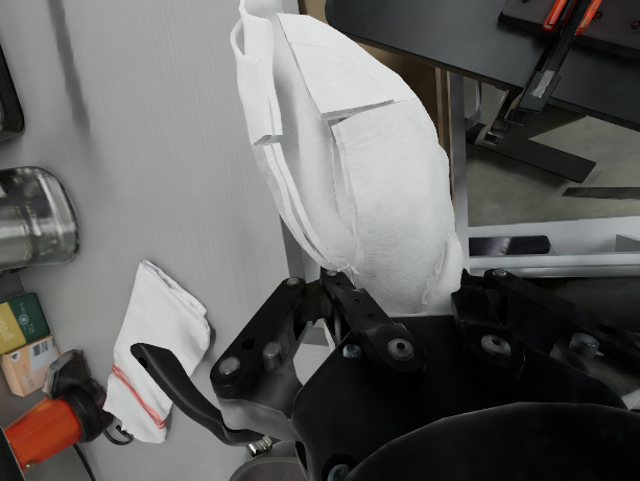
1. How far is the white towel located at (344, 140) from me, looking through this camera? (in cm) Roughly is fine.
9
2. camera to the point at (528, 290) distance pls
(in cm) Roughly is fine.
10
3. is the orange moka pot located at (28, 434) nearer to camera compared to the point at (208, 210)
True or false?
false
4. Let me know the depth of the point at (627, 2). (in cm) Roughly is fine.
18
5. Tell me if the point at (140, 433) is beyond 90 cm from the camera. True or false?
false
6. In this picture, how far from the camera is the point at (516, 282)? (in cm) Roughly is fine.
11
